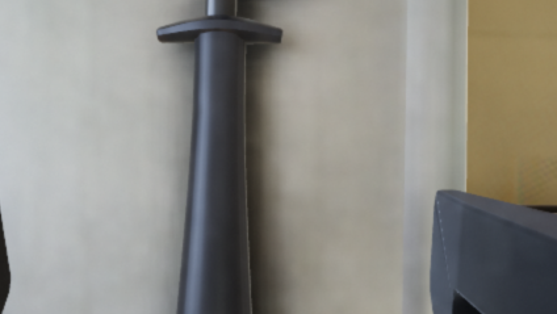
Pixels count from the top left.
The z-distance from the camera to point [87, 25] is 14.8 cm.
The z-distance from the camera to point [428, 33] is 14.4 cm.
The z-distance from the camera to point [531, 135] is 92.6 cm.
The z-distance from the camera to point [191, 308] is 13.4 cm.
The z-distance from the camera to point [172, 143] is 14.6 cm.
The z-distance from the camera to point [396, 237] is 14.3 cm.
